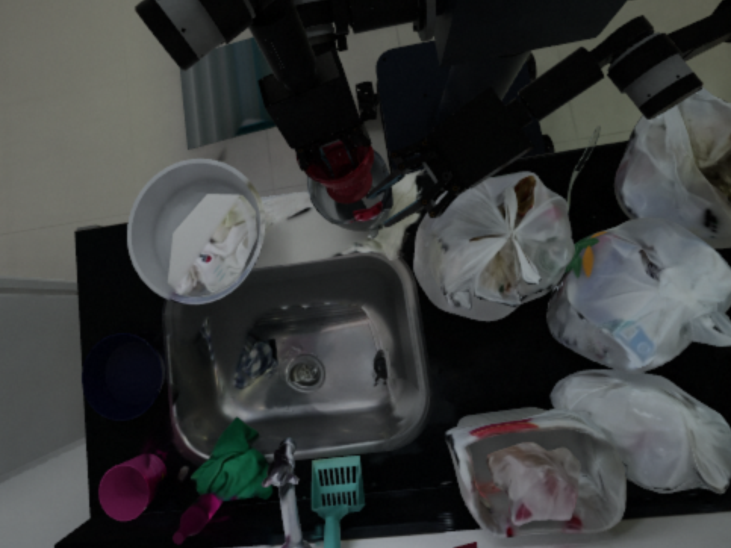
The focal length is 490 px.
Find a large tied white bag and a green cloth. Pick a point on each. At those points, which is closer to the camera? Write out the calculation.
Large tied white bag: at (482, 244), depth: about 72.7 cm
Green cloth: at (229, 465), depth: about 90.4 cm
Depths: 72.7 < 90.4
Answer: large tied white bag
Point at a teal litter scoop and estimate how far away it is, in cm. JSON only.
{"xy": [333, 512], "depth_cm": 79.6}
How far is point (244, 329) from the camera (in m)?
1.19
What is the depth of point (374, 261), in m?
1.04
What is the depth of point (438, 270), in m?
0.77
